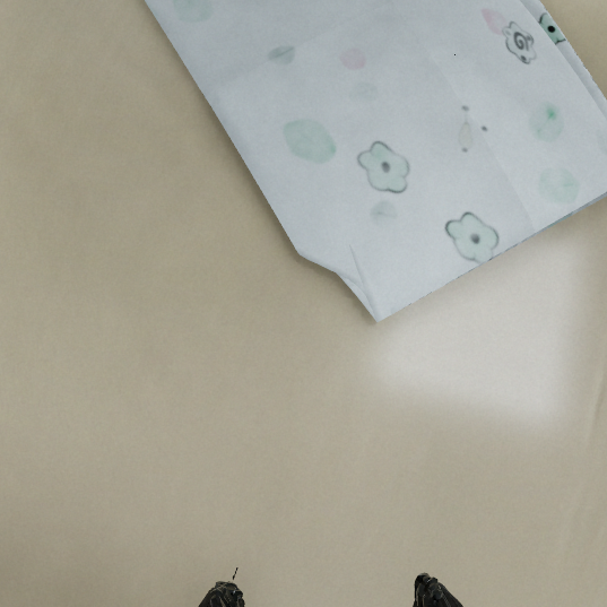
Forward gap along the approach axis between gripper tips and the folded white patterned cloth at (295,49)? 14.4 cm
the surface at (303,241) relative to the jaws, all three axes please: left: 0.2 cm; up: 3.2 cm; forward: 11.3 cm
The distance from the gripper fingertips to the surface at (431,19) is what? 18.8 cm
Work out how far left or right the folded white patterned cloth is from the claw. left: 0.5 cm
